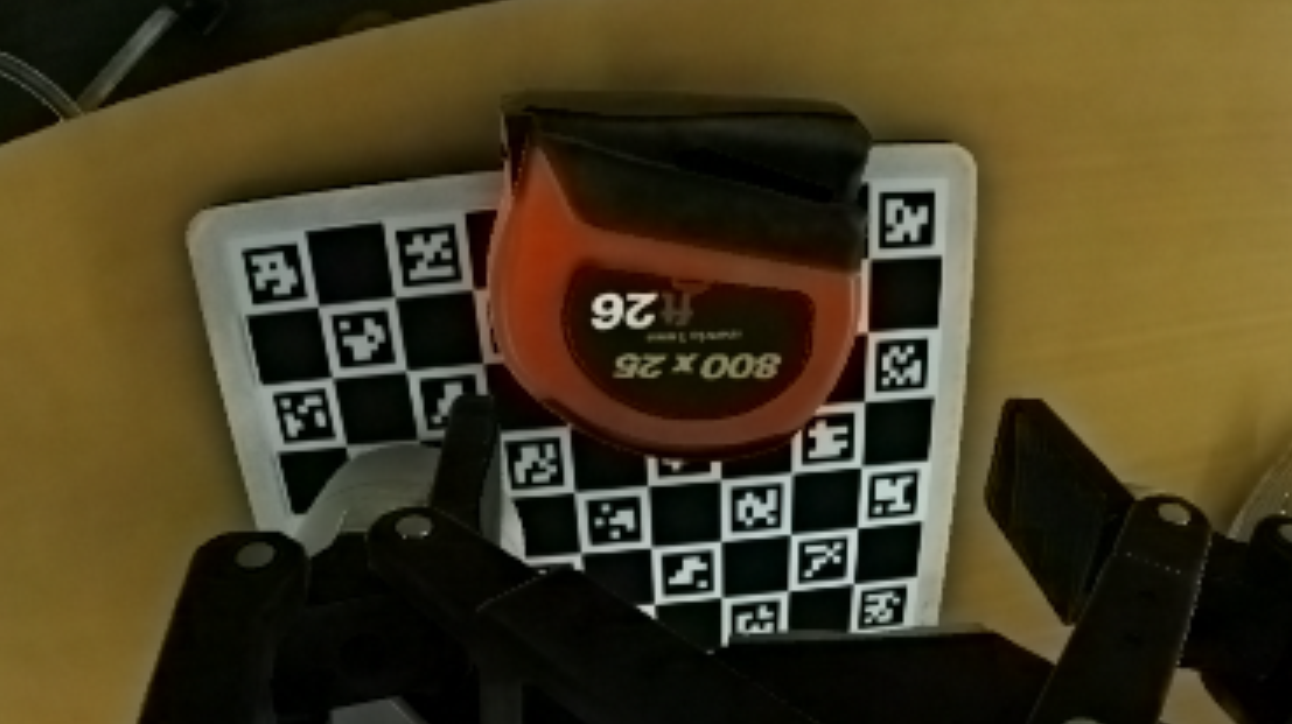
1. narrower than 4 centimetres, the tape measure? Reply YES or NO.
NO
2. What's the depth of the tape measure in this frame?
around 19.8 centimetres
